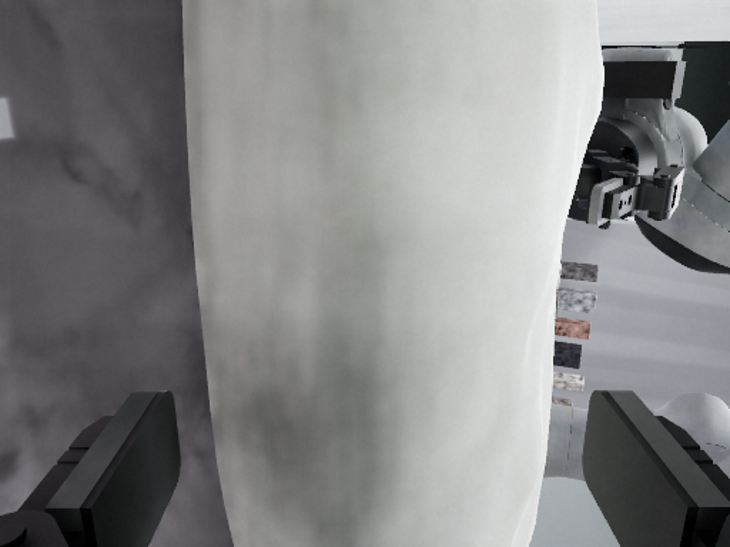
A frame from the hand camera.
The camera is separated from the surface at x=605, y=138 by 0.420 m.
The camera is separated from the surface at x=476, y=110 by 0.120 m.
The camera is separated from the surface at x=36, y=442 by 0.128 m.
